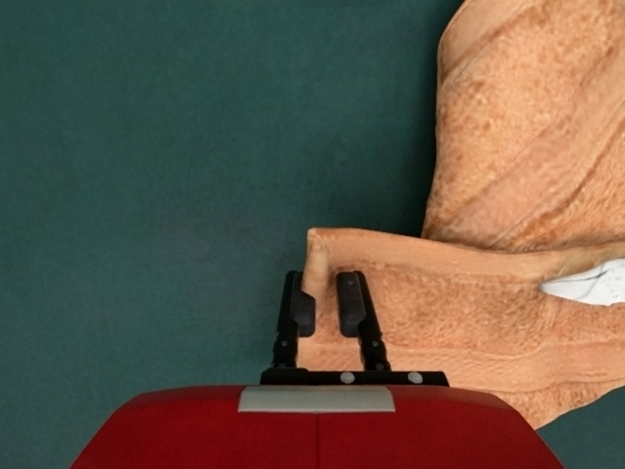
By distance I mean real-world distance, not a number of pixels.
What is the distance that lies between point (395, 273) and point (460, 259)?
29 millimetres

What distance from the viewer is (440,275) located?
0.158 meters

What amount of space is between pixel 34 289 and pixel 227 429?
0.216 m

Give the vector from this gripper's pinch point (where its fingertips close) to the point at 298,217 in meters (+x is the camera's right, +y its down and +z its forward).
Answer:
(-0.009, -0.027, 0.039)

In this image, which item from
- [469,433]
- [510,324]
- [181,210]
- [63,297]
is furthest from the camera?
[63,297]

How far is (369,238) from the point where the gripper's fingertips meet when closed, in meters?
0.030

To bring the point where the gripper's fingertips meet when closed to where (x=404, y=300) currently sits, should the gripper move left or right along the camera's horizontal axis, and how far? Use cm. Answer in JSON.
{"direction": "right", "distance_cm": 4.3}

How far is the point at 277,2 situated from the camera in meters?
0.147

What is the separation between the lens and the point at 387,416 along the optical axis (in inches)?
2.97

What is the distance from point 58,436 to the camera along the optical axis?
292mm

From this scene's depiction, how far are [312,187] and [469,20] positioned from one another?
0.325ft

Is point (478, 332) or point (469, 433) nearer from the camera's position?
point (469, 433)

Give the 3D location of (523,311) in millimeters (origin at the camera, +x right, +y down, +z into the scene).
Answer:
(101, 37, 164)

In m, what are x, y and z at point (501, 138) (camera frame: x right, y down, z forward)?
(0.076, -0.039, 0.139)

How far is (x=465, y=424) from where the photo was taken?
0.074 metres

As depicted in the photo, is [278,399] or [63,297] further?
[63,297]

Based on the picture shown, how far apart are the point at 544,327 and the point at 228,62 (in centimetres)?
20.3

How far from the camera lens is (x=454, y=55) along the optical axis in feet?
0.455

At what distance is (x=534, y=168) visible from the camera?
14.4 centimetres

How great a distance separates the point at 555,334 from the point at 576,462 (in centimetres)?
21.4

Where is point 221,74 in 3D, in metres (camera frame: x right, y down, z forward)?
(-0.043, -0.075, 0.160)

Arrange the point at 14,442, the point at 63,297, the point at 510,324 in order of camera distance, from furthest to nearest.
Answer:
the point at 14,442 → the point at 63,297 → the point at 510,324

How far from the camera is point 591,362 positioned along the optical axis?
19.7cm

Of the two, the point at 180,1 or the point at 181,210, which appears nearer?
the point at 180,1

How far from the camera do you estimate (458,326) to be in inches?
6.71

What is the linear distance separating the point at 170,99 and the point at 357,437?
16.2 cm

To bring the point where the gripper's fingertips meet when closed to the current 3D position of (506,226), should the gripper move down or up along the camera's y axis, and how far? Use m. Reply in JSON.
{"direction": "up", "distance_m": 0.021}
